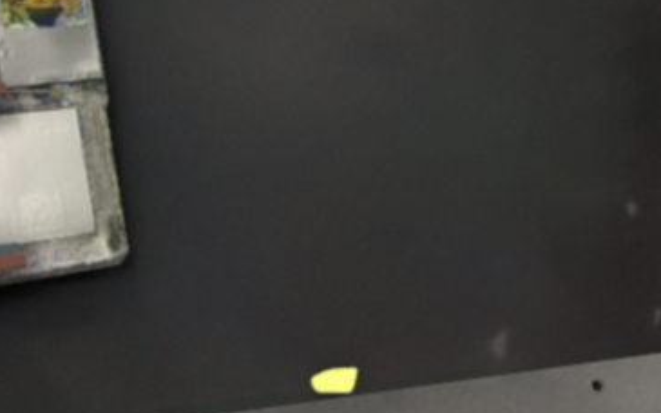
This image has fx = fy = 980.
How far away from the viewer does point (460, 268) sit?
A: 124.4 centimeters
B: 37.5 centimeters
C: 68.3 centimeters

B

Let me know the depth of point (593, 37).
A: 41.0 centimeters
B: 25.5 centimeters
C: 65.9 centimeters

A

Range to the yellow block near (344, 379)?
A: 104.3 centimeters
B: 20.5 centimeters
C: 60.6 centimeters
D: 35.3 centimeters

D

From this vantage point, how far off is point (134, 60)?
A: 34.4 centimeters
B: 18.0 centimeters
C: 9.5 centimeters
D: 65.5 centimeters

A

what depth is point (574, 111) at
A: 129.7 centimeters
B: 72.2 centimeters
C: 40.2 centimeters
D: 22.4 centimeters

C

